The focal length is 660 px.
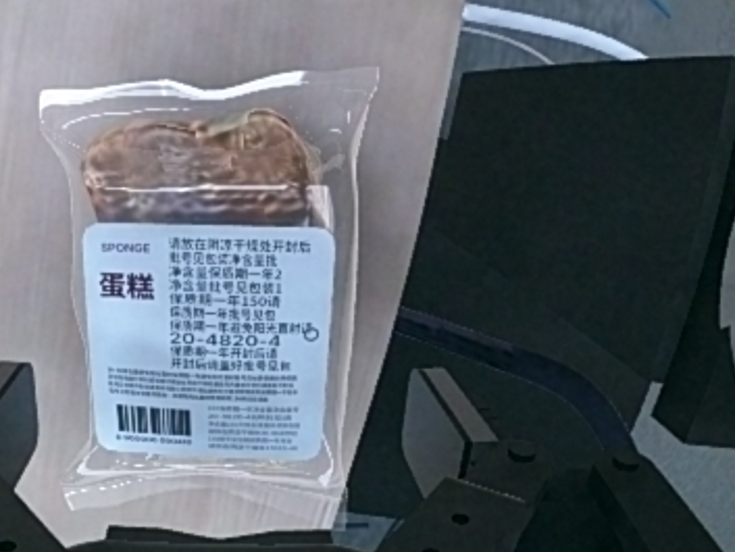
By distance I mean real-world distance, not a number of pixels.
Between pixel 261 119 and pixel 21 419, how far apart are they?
0.333ft

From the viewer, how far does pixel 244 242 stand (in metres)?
0.169

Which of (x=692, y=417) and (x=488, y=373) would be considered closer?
(x=692, y=417)

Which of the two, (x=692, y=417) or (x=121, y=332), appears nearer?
(x=121, y=332)

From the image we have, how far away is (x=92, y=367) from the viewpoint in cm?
17.1

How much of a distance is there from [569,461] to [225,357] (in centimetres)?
91.2

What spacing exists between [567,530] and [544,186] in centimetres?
31.6

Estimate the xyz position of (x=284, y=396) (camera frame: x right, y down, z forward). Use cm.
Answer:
(-2.3, 3.4, 18.3)

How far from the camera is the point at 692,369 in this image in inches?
10.16

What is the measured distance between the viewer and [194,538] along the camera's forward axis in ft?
0.273

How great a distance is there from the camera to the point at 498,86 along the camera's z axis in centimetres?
48.9

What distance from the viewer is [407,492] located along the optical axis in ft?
3.048

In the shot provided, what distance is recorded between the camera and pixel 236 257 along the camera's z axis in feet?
0.555

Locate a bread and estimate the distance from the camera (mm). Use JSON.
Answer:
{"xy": [175, 294], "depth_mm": 169}

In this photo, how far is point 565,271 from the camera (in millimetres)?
358

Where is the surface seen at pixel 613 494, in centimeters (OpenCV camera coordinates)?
(4.1, 3.4, 9.9)

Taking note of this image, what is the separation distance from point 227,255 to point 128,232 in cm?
2.7
